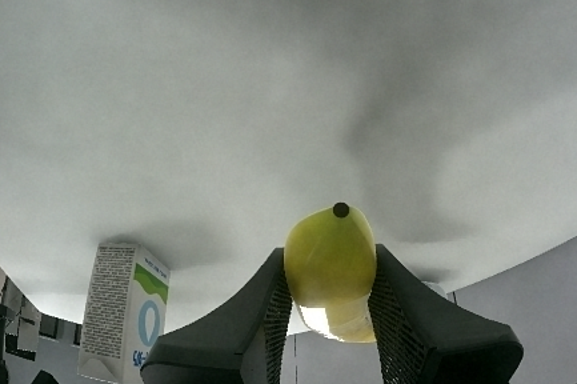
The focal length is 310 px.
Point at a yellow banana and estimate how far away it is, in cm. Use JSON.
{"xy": [347, 250], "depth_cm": 8.0}
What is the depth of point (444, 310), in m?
0.068
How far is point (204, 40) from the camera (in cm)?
8.7
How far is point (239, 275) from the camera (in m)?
0.269
